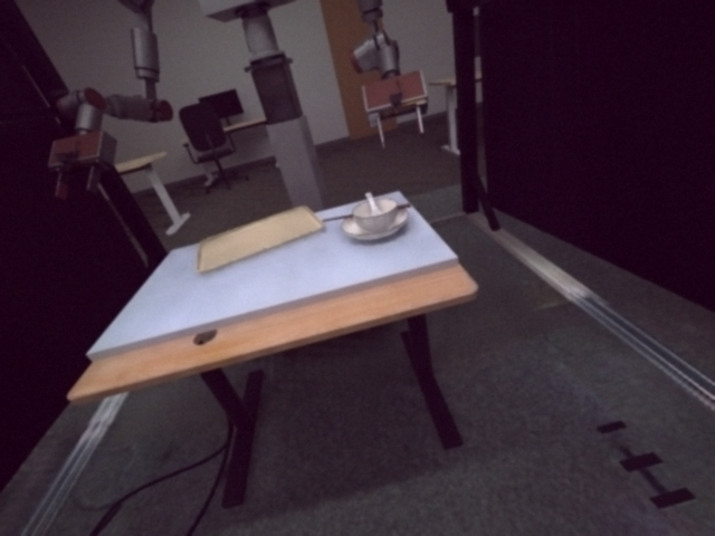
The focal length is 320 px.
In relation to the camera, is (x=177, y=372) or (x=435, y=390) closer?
(x=177, y=372)

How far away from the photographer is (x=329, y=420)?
1.10m

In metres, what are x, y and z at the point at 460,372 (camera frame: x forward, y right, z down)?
(1.146, 0.372, 0.376)

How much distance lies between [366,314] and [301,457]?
682 millimetres

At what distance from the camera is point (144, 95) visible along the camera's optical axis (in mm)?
1184

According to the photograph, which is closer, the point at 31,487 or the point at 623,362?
the point at 623,362

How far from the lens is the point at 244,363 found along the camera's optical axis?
56.51 inches

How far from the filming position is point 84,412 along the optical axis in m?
1.40

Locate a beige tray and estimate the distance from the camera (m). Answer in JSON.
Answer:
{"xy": [208, 255], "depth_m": 0.972}

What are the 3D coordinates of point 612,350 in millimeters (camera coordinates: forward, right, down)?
(1088, 873, 281)

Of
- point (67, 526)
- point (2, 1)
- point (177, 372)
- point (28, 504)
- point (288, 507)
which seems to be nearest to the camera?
point (177, 372)

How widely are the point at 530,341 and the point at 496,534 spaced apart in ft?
2.14

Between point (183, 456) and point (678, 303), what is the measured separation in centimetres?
188.2

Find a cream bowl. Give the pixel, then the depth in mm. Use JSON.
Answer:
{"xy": [373, 222], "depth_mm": 766}

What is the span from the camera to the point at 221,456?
42.32 inches

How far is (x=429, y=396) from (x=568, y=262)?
3.322 feet

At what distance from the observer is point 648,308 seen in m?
1.20

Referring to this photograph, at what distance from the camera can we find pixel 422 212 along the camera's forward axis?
2401mm

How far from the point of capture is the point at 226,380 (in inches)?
39.74
